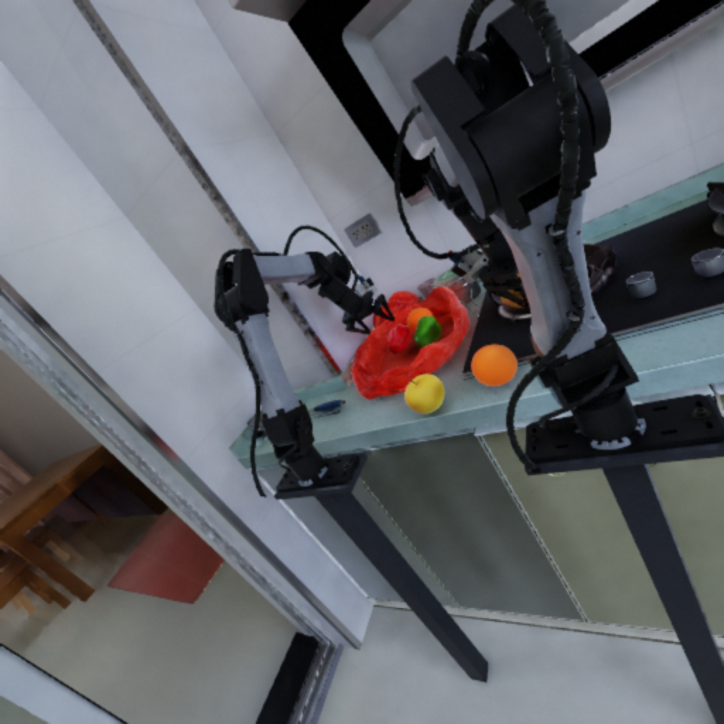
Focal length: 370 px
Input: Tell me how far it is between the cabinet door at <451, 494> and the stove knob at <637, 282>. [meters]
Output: 0.554 meters
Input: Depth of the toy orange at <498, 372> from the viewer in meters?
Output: 0.651 meters
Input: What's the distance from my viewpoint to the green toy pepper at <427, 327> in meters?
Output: 0.962 meters
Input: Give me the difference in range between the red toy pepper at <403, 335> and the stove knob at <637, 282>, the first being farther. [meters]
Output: 0.401 meters
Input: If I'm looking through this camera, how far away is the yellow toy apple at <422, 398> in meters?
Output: 0.700 meters
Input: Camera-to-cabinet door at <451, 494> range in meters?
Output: 0.851 meters
